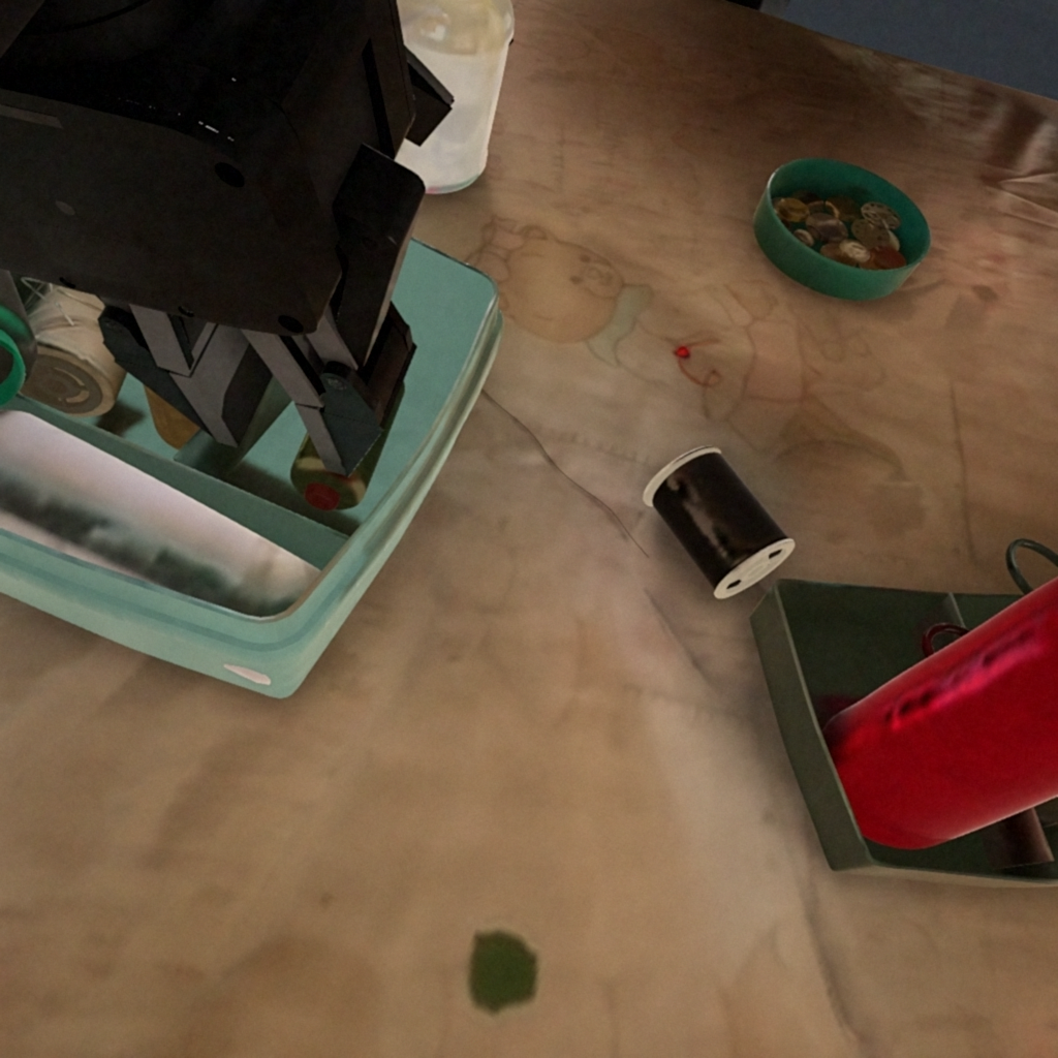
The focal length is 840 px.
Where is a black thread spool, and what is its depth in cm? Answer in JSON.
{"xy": [729, 534], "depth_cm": 28.3}
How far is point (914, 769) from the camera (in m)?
0.22
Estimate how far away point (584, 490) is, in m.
0.32
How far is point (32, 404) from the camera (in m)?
0.26
